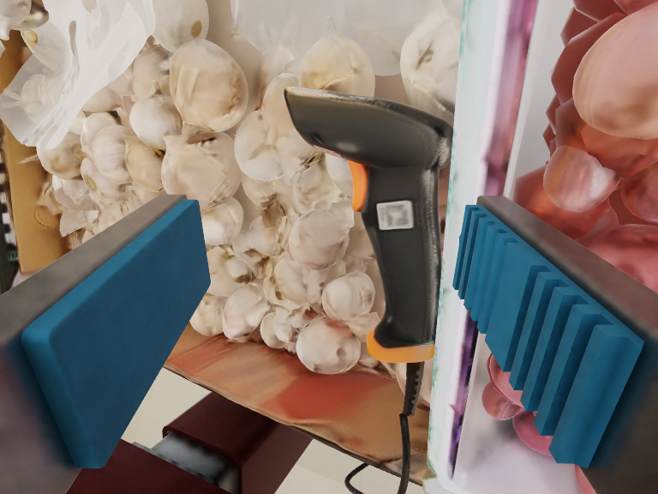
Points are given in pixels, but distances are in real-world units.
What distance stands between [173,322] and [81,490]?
18.17 inches

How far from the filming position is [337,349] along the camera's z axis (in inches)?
12.44

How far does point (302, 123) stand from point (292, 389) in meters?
0.218

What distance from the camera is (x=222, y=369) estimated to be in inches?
12.98

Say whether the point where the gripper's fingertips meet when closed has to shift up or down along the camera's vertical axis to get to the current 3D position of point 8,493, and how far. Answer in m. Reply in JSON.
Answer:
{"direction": "down", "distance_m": 0.025}

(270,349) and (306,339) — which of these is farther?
(270,349)

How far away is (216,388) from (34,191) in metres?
0.354

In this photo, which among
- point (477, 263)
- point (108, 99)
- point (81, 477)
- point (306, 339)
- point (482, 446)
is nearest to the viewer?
point (477, 263)

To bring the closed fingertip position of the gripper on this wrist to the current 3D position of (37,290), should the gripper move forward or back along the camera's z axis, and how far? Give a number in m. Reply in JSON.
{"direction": "back", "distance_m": 0.040}

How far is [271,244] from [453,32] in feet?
0.703

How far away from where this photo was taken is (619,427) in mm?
41

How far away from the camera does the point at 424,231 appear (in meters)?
0.202

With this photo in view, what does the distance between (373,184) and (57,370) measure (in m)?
0.184

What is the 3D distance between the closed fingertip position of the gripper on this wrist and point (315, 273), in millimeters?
233

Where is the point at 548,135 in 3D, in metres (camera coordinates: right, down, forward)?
(0.119, -0.061, 0.198)

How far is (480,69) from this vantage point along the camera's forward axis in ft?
0.333

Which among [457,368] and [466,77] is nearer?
[466,77]

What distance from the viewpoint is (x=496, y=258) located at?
0.064 m

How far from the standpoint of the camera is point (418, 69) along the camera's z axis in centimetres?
21.0

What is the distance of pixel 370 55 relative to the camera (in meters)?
0.253

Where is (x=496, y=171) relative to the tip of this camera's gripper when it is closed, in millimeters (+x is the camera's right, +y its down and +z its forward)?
(49, -21, 24)

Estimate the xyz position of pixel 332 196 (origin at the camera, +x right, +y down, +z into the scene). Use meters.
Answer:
(0.003, -0.040, 0.291)

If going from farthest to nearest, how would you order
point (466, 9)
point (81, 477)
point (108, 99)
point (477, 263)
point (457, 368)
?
point (81, 477)
point (108, 99)
point (457, 368)
point (466, 9)
point (477, 263)

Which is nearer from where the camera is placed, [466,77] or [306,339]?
[466,77]

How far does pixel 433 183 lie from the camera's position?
201 millimetres

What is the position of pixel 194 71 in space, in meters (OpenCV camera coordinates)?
(-0.097, -0.126, 0.263)

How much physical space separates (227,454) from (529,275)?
51.4 centimetres
